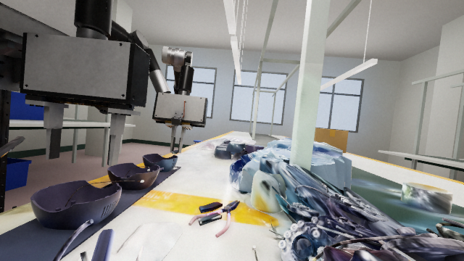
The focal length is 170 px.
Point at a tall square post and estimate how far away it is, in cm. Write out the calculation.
Pixel: (307, 75)
Opposite edges: (298, 83), (320, 85)
Size in the image = sqrt((320 - 298)^2 + (85 - 83)^2) = 22 px
Real size ≈ 4.2 cm
Distance from the camera = focal length * real size / size in the image = 170 * 4.2 / 22 = 32.5 cm
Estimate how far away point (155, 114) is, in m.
0.511
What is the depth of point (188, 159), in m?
0.747
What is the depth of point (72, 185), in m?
0.293
